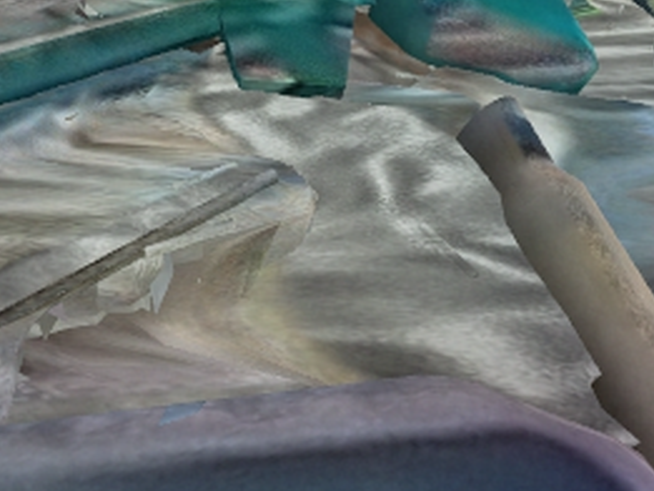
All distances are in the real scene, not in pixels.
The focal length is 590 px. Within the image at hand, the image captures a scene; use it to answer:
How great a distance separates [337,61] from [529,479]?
0.411 ft

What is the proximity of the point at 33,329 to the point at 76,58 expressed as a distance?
0.073 metres

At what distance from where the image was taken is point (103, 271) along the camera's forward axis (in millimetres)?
98

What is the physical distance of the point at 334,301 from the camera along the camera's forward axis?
0.390 feet

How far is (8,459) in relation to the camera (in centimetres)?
6.8

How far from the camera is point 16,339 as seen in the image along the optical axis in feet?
0.281

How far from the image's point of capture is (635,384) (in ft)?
0.351

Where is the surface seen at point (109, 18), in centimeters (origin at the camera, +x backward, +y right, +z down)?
(-16.9, -6.5, -6.7)

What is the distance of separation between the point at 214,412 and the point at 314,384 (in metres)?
0.025

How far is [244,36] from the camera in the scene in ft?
0.542

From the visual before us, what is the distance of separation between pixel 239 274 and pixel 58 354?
0.037 metres

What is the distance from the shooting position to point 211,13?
0.553ft

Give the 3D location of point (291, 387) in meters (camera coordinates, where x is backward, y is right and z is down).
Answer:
(-0.098, -0.006, 0.023)

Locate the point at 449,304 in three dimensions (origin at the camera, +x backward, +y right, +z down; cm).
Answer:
(-11.8, 2.3, 1.1)

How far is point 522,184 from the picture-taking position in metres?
0.131

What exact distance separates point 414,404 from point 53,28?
13.6 centimetres

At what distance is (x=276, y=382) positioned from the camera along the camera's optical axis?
9.8 cm
